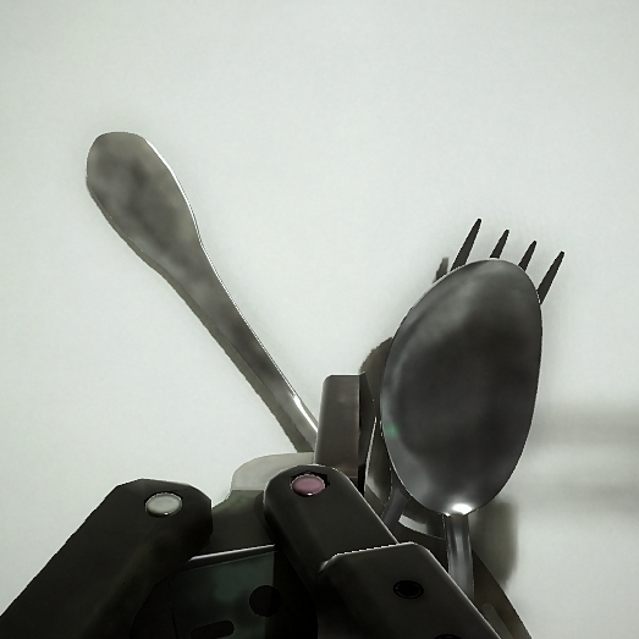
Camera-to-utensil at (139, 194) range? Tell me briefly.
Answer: Approximately 21.2 centimetres.
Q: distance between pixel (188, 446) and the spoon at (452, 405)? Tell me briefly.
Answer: approx 6.3 centimetres
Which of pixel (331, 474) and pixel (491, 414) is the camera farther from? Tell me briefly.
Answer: Pixel (491, 414), I'd say.
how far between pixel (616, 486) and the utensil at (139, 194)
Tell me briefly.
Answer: They're about 13.1 centimetres apart.
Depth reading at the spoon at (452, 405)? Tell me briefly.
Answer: Depth: 21.4 centimetres.
